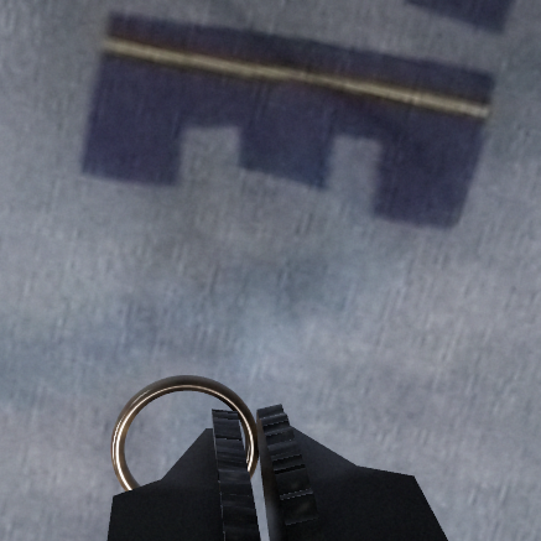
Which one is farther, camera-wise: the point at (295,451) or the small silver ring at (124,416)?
Of the point at (295,451) and the small silver ring at (124,416), the one with the larger depth is the small silver ring at (124,416).
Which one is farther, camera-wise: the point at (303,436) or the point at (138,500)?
Of the point at (303,436) and the point at (138,500), the one with the larger depth is the point at (303,436).
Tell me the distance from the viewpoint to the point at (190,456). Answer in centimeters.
The distance between the lens and the point at (190,456) is 11.8 cm.
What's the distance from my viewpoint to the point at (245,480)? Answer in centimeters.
The point at (245,480) has a depth from the camera of 10.0 cm.
